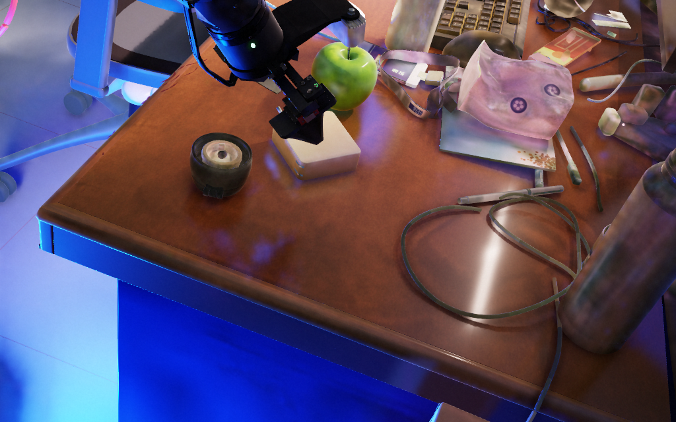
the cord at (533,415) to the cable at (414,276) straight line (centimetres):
16.8
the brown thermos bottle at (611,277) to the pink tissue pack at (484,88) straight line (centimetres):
33.0
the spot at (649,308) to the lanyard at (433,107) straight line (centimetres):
40.4
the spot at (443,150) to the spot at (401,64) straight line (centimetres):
18.2
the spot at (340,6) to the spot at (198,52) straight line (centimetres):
14.2
